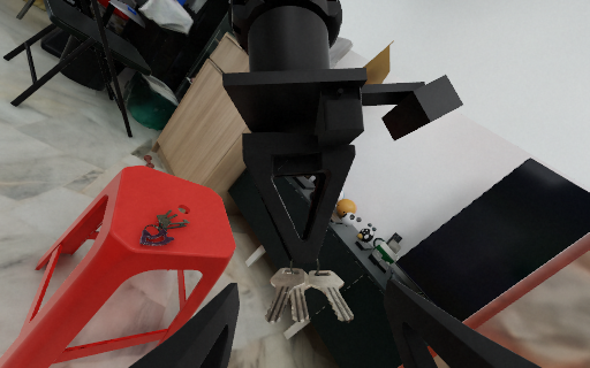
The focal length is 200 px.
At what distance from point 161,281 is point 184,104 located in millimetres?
993

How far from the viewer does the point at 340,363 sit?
2.570 feet

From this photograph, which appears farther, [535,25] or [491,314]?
[535,25]

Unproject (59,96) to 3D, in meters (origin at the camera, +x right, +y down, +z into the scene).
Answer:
(-1.350, -0.505, 1.133)

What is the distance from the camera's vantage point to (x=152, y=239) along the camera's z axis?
39.8 centimetres

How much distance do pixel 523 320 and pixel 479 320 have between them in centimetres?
3.0

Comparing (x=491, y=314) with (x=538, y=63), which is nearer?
(x=491, y=314)

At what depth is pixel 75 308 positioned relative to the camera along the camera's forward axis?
368 mm

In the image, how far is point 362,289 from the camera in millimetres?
779

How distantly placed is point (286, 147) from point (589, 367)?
0.958 feet

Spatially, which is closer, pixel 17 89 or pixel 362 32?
pixel 17 89

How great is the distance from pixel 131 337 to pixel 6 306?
31.4 centimetres

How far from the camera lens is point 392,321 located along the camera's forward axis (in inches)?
3.14

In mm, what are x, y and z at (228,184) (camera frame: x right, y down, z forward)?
(-389, 3, 1160)

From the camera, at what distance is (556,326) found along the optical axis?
0.166m

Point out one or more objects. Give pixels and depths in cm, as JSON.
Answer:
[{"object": "red plastic stool", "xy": [76, 304], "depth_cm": 36.5}, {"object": "black folding chair", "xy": [69, 18], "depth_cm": 91.0}, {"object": "silver keys", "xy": [292, 283], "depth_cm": 11.9}]

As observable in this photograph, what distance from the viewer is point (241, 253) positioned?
121.9 centimetres

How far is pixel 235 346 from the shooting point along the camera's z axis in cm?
79.5
